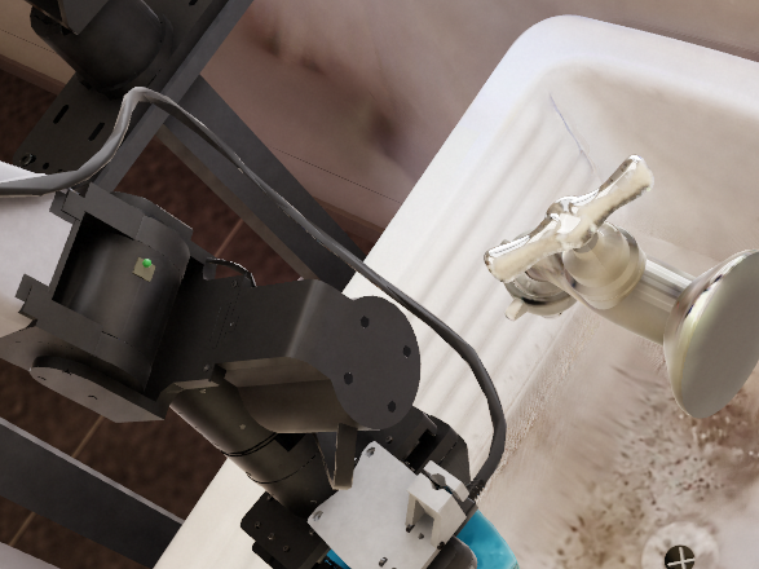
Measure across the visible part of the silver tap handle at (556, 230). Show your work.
Actual size ≈ 5.5 cm
Endpoints: (489, 271), (652, 173)
Size in the image = √((652 − 489)² + (271 − 173)²) = 190 px
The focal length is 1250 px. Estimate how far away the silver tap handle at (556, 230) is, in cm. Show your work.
Depth = focal length × actual size ÷ size in the image = 1250 × 5.5 ÷ 190 = 36.2 cm
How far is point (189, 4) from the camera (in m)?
0.811
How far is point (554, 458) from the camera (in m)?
0.911
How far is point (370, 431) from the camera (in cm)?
63.8
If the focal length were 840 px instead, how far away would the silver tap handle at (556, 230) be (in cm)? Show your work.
Depth = focal length × actual size ÷ size in the image = 840 × 5.5 ÷ 190 = 24.3 cm
